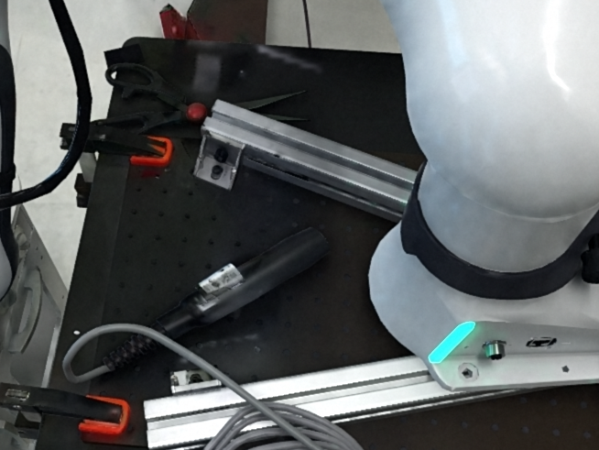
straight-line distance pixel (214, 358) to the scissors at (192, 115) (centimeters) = 25.6
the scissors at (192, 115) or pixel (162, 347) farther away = scissors at (192, 115)
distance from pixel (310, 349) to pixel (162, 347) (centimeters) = 12.9
